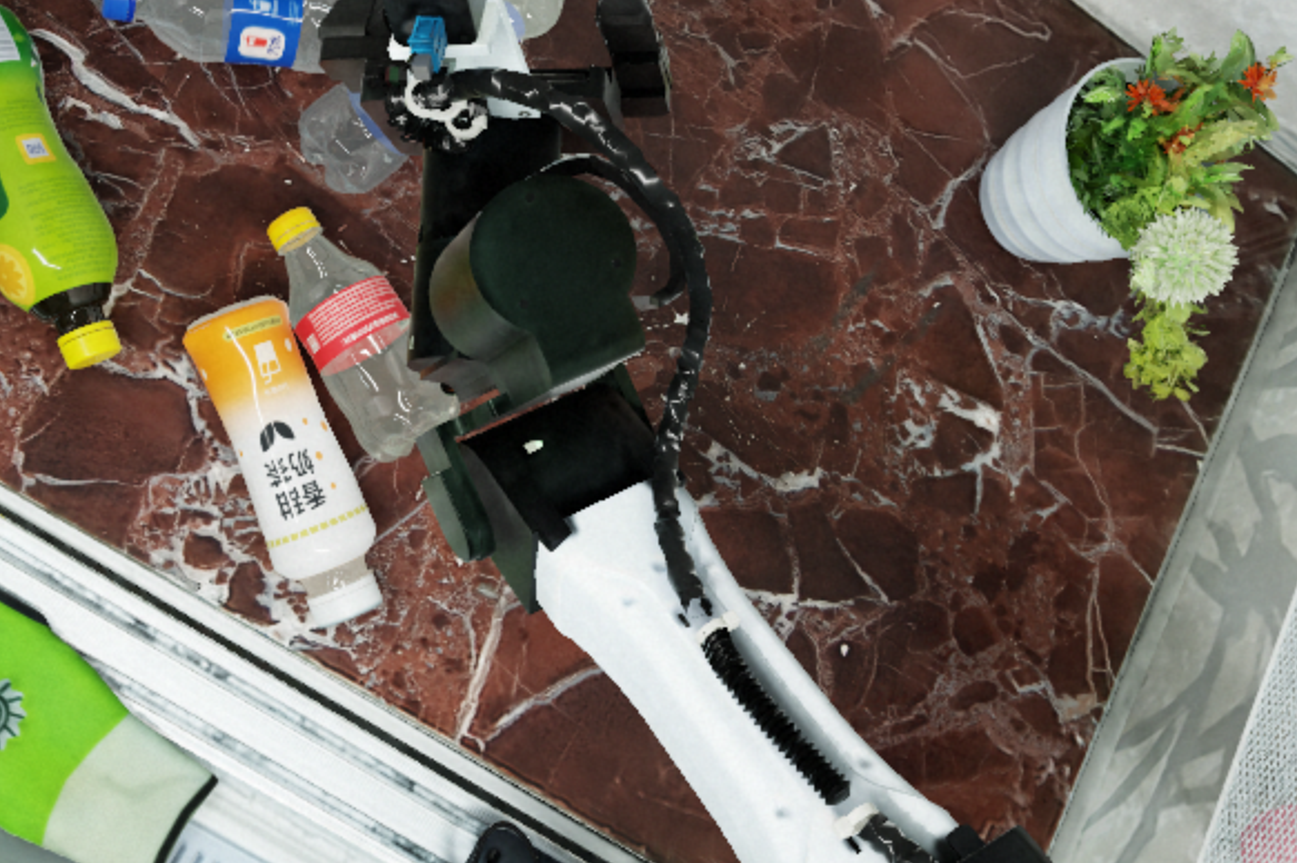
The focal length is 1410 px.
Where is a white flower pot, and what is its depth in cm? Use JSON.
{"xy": [1106, 174], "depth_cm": 89.1}
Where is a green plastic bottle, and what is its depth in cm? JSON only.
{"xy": [7, 176], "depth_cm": 74.1}
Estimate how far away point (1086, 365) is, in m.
1.019
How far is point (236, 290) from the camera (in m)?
0.835
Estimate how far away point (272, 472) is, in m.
0.773
